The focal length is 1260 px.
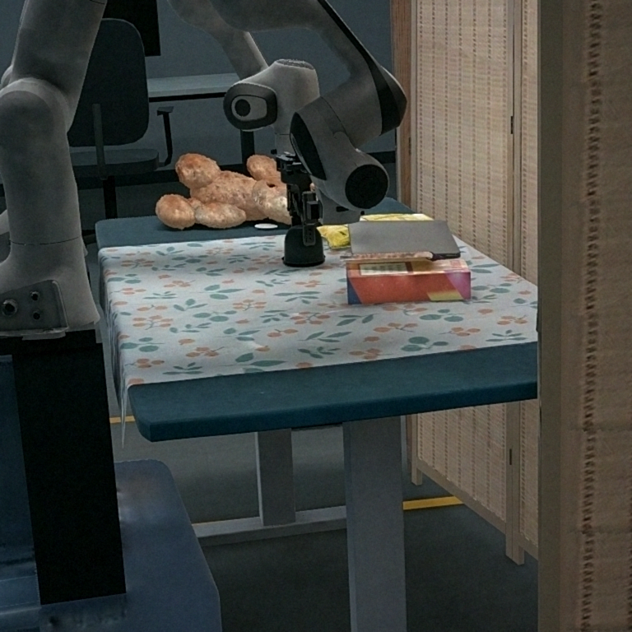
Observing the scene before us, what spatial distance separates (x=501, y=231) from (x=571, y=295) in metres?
1.054

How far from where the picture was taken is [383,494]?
75.06 inches

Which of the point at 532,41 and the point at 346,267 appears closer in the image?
the point at 346,267

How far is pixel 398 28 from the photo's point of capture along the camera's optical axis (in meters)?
2.993

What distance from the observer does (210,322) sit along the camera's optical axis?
2046 millimetres

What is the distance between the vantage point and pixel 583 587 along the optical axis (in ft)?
5.696

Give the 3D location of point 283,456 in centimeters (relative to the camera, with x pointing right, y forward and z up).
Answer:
(-7.6, 294.2, -32.8)

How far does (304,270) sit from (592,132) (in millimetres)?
895

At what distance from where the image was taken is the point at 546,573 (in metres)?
1.717

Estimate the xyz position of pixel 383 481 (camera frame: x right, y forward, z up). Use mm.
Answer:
(102, 1901, -250)

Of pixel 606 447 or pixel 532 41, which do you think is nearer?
pixel 606 447

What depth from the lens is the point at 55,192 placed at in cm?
191.8

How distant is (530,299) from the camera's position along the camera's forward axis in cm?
209.3

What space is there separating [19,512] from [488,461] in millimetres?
1126

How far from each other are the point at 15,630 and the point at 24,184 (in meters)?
0.726

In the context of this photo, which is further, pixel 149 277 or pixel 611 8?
pixel 149 277

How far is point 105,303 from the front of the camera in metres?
2.422
